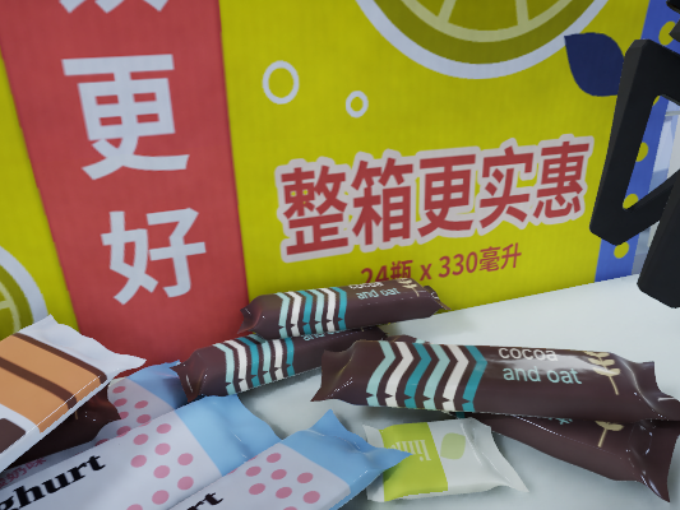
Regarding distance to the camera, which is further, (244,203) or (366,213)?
(366,213)

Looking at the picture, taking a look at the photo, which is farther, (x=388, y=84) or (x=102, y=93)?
(x=388, y=84)

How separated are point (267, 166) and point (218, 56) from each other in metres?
0.056

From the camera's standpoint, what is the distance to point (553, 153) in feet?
1.007

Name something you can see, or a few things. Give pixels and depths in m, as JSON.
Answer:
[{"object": "dark brown candy bar", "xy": [435, 378], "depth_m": 0.210}, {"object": "little green sweet", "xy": [458, 453], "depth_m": 0.202}]

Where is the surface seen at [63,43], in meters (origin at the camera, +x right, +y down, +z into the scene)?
(-0.115, -0.088, 0.211)

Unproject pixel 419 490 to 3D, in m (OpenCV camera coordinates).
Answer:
(0.029, 0.087, 0.188)

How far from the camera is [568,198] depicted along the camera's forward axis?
0.323m

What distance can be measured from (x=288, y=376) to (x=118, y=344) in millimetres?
93

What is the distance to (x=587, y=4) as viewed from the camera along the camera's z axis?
27.3 cm

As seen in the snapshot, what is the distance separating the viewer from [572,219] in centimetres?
33.0

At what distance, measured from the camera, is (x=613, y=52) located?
0.291 meters

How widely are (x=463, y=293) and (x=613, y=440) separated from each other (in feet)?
0.469

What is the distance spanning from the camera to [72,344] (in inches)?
8.60

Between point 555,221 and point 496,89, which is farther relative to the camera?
point 555,221

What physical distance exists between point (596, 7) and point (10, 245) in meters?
0.322

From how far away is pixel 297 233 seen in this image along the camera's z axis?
10.90 inches

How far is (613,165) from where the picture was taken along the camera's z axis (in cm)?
20.8
